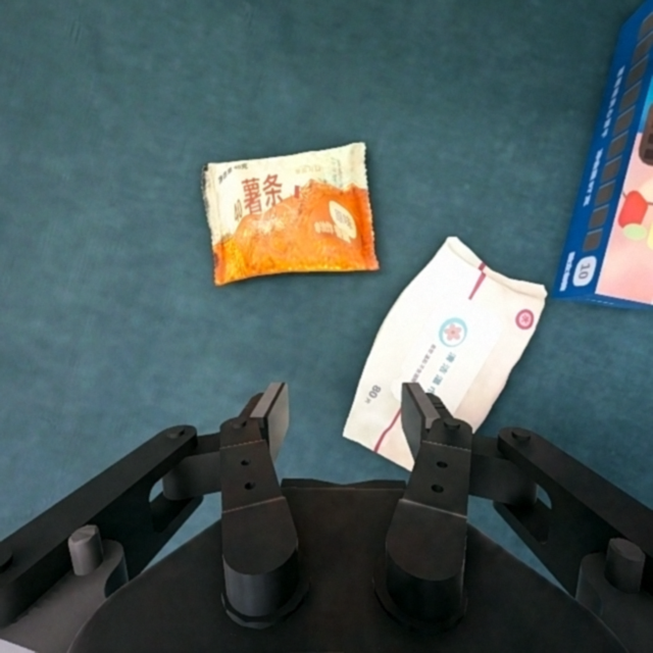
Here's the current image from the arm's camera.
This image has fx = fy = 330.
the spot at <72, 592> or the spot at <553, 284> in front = The spot at <72, 592>
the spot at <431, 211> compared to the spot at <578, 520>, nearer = The spot at <578, 520>
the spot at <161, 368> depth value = 29.5 cm
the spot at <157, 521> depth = 9.5 cm
